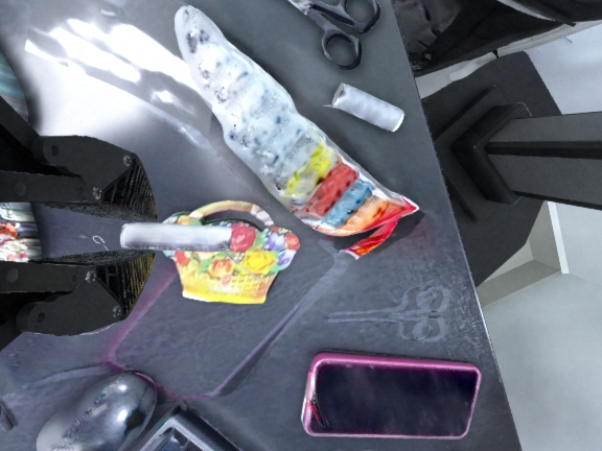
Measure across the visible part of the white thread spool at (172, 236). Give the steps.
True size ≈ 5.8 cm
Opposite edges: (120, 234), (230, 239)
Apparent size = √((230 - 120)² + (239 - 234)²) = 110 px
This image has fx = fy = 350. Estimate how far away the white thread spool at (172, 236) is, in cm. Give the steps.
Distance from the camera = focal length · true size / apparent size = 350 · 5.8 / 110 = 18.5 cm
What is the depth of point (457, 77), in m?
0.67
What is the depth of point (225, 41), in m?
0.25
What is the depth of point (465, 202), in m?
0.85
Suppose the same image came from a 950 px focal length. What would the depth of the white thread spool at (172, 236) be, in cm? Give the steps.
Distance from the camera = focal length · true size / apparent size = 950 · 5.8 / 110 = 50.1 cm
